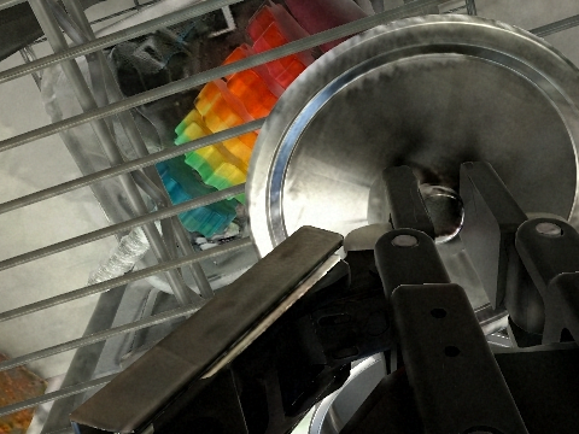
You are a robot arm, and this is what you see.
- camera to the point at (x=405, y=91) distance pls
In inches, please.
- 6.3 inches
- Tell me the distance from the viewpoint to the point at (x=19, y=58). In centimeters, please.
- 92.0 centimeters
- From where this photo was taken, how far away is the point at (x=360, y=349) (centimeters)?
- 12.5 centimeters
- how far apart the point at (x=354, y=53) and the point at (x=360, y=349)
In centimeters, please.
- 7.1 centimeters
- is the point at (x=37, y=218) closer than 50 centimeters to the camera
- no
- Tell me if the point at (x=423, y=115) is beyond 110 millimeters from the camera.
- yes
